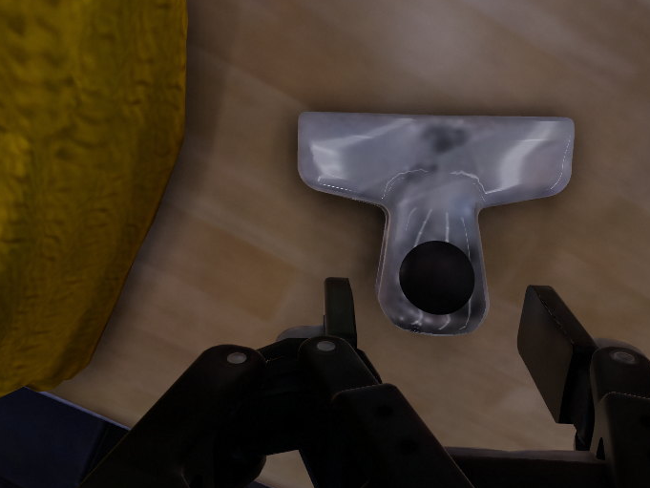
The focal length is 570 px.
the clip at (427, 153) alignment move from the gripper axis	Left 0 centimetres, up 4 centimetres.
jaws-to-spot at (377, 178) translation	Left 2 centimetres, up 3 centimetres, forward 2 centimetres.
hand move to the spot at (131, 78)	Left 8 centimetres, up 7 centimetres, forward 1 centimetre.
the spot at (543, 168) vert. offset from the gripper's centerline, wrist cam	Up 4 centimetres.
